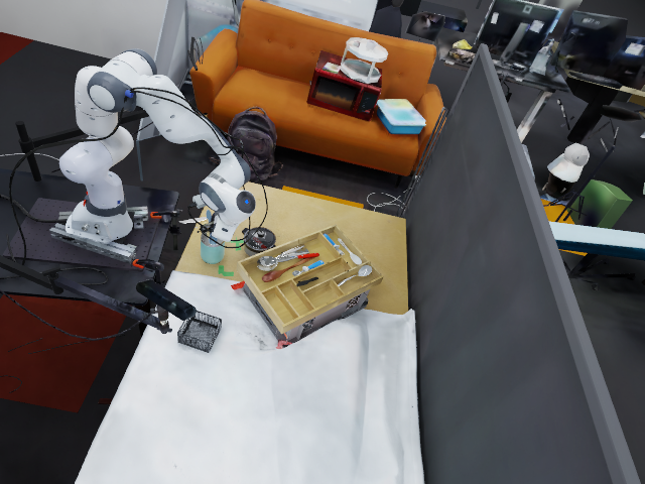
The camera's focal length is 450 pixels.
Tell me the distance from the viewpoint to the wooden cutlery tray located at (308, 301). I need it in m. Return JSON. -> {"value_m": 1.5}
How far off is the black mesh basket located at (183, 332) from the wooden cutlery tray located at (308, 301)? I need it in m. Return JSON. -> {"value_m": 0.4}
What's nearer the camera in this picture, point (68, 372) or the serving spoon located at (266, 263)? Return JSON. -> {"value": "serving spoon located at (266, 263)"}
